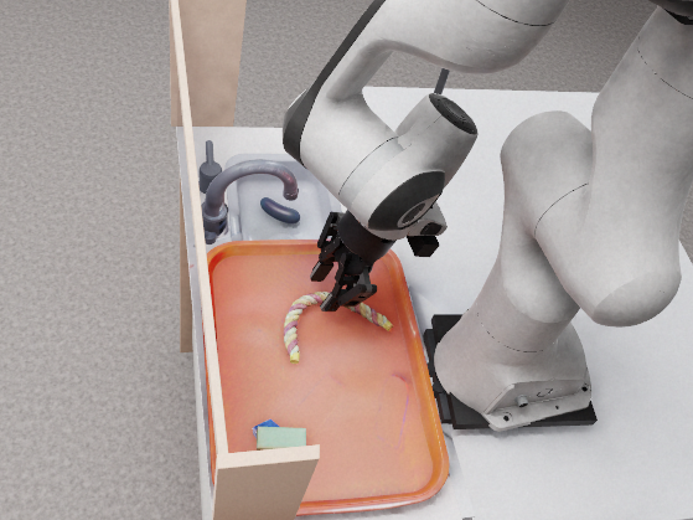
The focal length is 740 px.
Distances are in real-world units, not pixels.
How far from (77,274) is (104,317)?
0.148m

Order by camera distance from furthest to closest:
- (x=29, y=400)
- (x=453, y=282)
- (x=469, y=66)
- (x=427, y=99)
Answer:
1. (x=29, y=400)
2. (x=453, y=282)
3. (x=427, y=99)
4. (x=469, y=66)

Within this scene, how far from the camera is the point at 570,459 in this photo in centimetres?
100.8

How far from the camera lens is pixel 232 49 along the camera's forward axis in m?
1.139

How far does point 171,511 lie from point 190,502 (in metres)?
0.043

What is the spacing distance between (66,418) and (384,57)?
1.274 m

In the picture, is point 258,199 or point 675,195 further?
point 258,199

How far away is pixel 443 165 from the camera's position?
2.671 feet

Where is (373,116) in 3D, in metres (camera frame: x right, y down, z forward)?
(0.029, -0.155, 0.798)

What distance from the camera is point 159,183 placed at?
6.991ft

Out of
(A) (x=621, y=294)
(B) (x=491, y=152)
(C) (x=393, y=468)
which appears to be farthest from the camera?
(B) (x=491, y=152)

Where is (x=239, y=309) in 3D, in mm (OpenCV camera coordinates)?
(-150, 70, 1045)

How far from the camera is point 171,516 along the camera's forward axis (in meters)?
1.586

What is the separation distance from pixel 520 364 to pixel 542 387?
0.248 ft

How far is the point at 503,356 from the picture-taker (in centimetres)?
91.1

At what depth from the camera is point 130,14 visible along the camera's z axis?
8.399 feet

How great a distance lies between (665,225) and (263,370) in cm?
54.2

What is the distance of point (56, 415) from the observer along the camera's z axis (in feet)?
5.491

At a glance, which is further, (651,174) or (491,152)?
(491,152)

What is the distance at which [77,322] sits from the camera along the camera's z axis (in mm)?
1821

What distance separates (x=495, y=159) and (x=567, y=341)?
0.472 metres

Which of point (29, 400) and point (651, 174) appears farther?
point (29, 400)

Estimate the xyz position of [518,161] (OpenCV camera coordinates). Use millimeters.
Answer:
(182, -104, 785)
